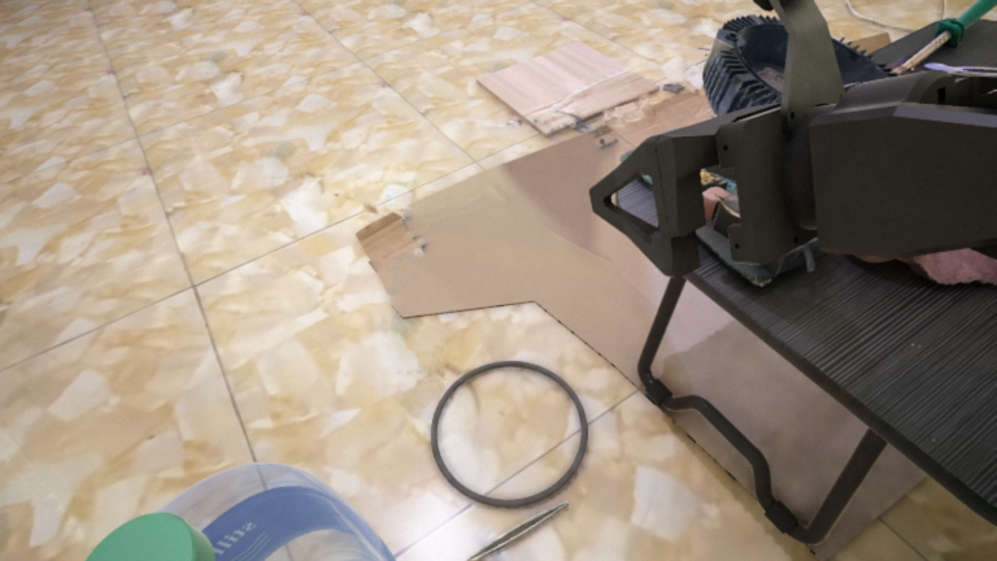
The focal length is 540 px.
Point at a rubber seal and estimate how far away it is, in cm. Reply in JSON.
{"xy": [445, 396], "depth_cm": 64.4}
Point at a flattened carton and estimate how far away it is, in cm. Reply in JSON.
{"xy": [551, 95], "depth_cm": 108.2}
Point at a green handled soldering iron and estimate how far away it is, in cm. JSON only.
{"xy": [943, 37], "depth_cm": 61.0}
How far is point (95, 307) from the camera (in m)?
0.79
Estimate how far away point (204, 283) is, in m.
0.81
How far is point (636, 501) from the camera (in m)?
0.56
